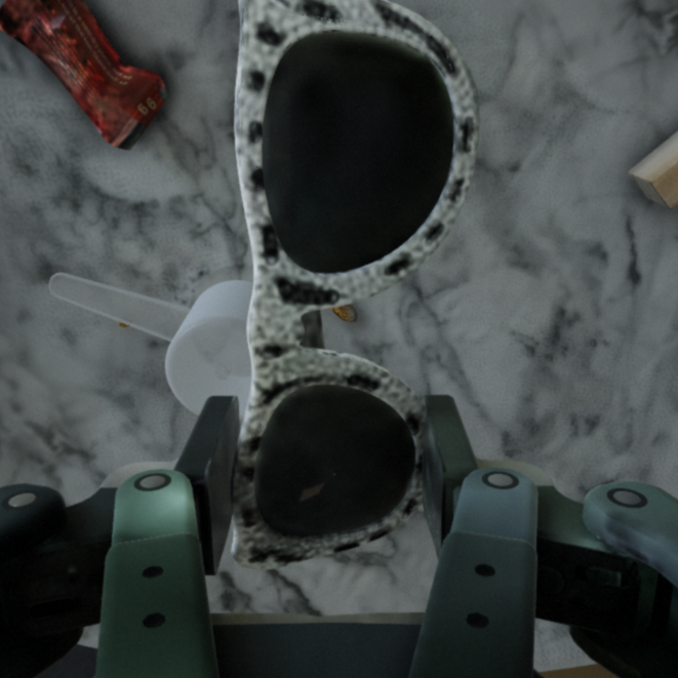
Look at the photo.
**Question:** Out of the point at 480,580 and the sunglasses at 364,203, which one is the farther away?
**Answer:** Looking at the point at 480,580 and the sunglasses at 364,203, the one further back is the sunglasses at 364,203.

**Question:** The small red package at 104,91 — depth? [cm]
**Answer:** Along the camera's viewing axis, the small red package at 104,91 is 26.7 cm out.

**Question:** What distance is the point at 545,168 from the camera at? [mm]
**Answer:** From the viewpoint of this photo, the point at 545,168 is 285 mm away.

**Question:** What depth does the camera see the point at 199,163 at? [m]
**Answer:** The depth of the point at 199,163 is 0.288 m.

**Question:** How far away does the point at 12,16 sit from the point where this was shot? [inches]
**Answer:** The range from the camera to the point at 12,16 is 10.3 in.

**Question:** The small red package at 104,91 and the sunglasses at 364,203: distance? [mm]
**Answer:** The sunglasses at 364,203 lies at a distance from the small red package at 104,91 of about 183 mm.

